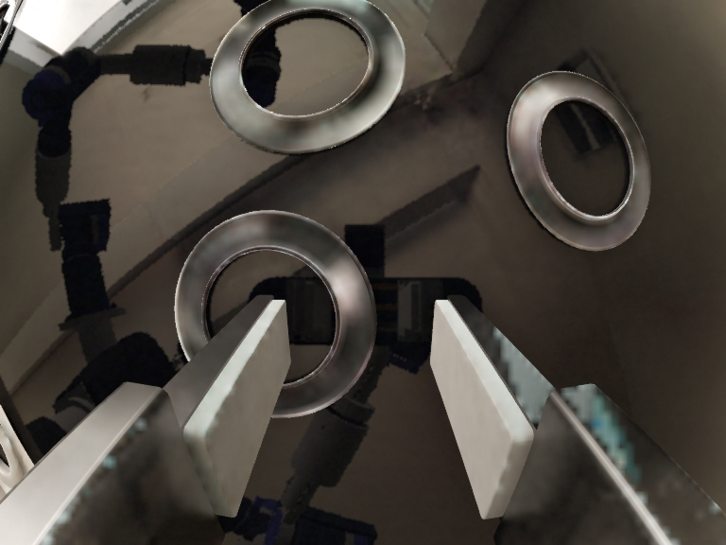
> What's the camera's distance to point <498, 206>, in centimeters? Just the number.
10.0
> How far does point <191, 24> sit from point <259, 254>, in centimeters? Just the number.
9.6
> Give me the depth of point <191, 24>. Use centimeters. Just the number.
9.6
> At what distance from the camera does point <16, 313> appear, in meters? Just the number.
0.104
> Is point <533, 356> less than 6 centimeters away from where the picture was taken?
Nope.
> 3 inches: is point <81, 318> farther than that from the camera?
Yep.
